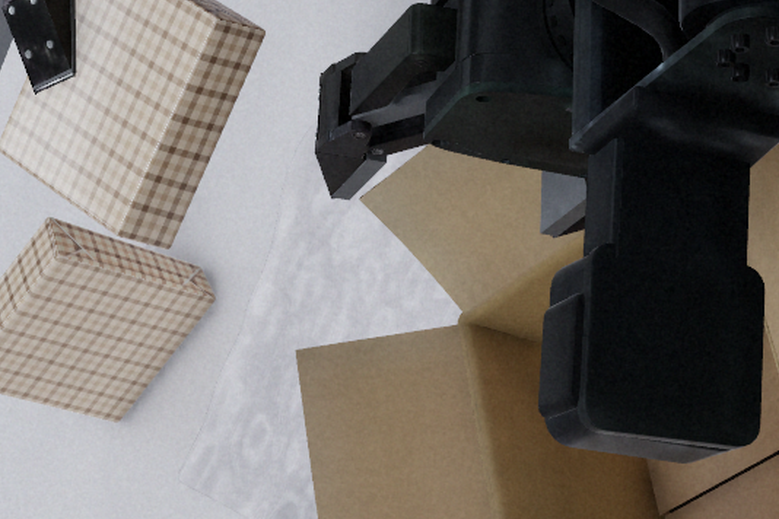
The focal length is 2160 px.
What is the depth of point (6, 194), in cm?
139.2
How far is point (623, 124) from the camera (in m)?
0.524
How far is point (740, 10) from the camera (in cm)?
48.3
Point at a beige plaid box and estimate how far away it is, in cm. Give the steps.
Position in the image: (67, 349)
Edges: (23, 399), (140, 246)
Size in the image = √((140 − 23)² + (399 − 246)²) = 193 px
Actual size ≈ 10.7 cm
Distance = focal length × actual size / size in the image = 2160 × 10.7 / 193 = 119.8 cm
